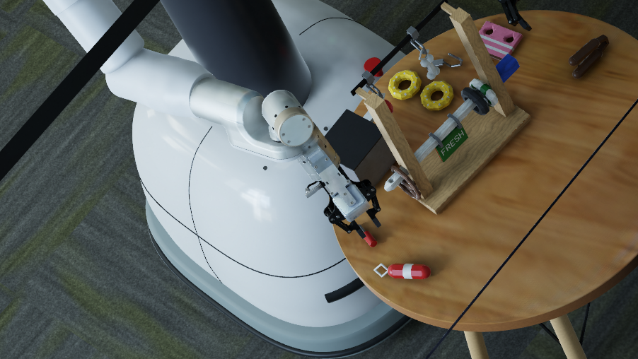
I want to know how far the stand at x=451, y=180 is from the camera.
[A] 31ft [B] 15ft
[B]
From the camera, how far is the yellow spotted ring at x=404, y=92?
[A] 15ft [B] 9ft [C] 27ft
[A]
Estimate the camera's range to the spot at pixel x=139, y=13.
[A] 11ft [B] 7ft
[A]
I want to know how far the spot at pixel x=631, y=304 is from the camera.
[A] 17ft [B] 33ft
[A]
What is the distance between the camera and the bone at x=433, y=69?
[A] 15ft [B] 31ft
[A]
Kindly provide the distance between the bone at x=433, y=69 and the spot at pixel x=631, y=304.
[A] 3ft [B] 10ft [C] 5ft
[A]
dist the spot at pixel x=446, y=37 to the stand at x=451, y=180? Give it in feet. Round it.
1ft
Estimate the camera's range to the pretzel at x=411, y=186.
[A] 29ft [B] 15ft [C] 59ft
[B]
